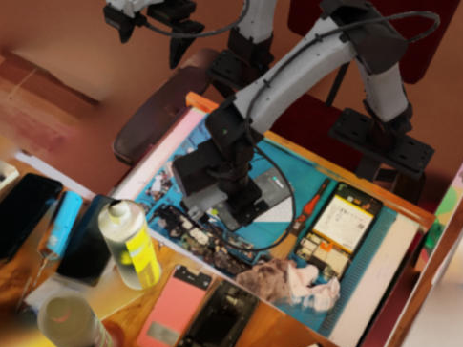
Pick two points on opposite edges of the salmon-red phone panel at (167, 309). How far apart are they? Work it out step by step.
True size ≈ 6.6 cm
Edges: (154, 302), (188, 321)
Size in the image = √((188 − 154)² + (321 − 302)²) = 39 px
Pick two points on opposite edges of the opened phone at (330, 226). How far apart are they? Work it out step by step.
True size ≈ 9.7 cm
Edges: (315, 217), (358, 244)
Size in the image = √((358 − 315)² + (244 − 217)²) = 51 px
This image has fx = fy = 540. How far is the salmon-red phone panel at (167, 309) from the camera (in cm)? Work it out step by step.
Depth = focal length × true size / size in the image = 540 × 6.6 / 39 = 91.4 cm
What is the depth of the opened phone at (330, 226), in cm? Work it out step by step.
Depth = focal length × true size / size in the image = 540 × 9.7 / 51 = 102.7 cm
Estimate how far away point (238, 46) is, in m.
1.109
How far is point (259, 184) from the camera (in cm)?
110.8
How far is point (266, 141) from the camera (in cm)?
116.7
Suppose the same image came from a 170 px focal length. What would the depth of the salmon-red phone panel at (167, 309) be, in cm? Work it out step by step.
Depth = focal length × true size / size in the image = 170 × 6.6 / 39 = 28.8 cm
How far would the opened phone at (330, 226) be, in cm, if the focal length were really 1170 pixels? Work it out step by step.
Depth = focal length × true size / size in the image = 1170 × 9.7 / 51 = 222.5 cm
